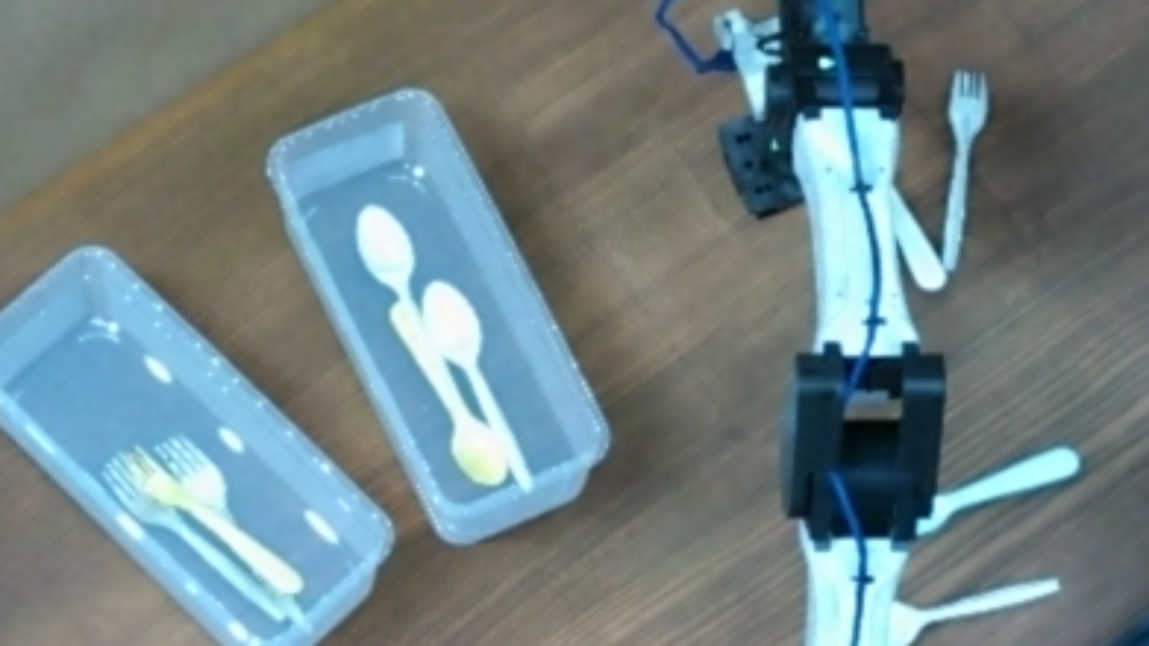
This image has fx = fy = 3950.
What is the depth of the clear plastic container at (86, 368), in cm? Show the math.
Physical size ≈ 32.3 cm
Opposite edges: (17, 298), (343, 619)
Size in the image = √((343 − 17)² + (619 − 298)²) = 458 px
Distance = focal length × physical size ÷ size in the image = 3950 × 32.3 ÷ 458 = 278.6 cm
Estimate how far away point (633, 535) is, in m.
2.809
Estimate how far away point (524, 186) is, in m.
2.929
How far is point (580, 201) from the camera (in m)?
2.924
